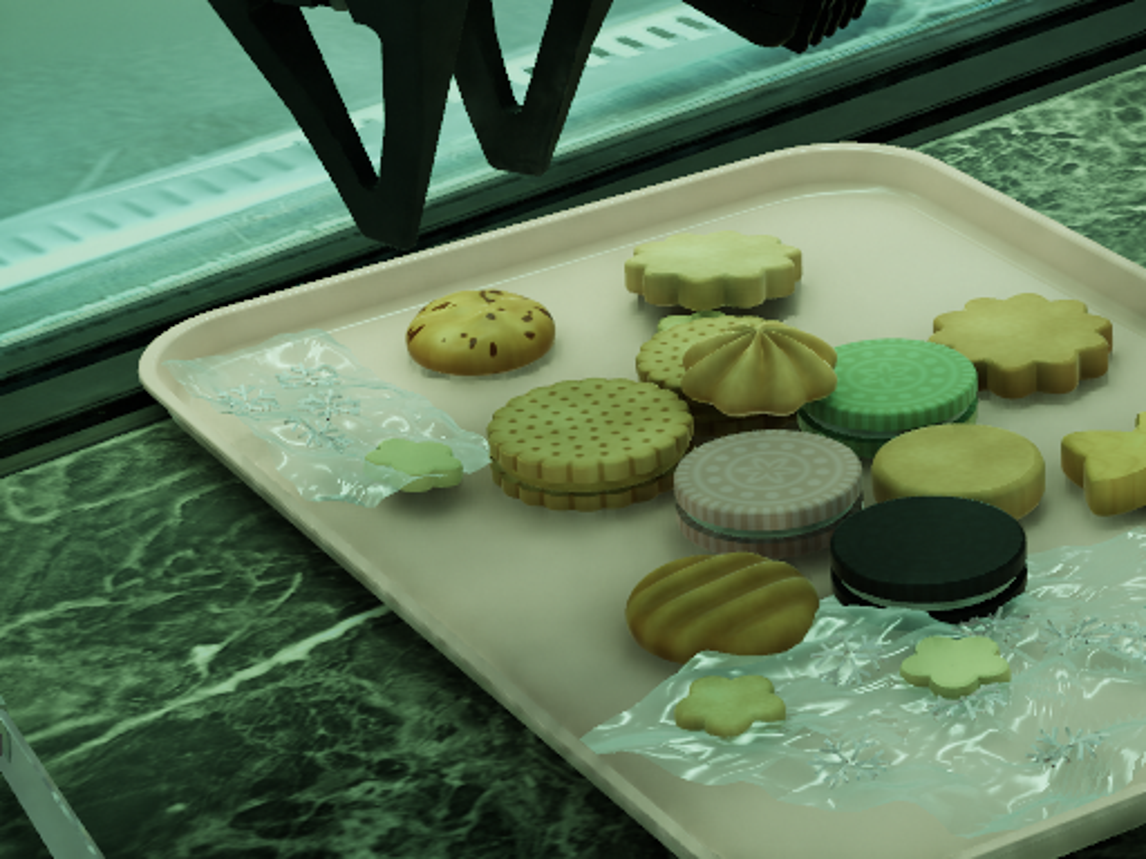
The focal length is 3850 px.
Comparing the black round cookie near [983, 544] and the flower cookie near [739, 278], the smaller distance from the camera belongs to the black round cookie.
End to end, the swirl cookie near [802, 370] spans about 3.3 cm.
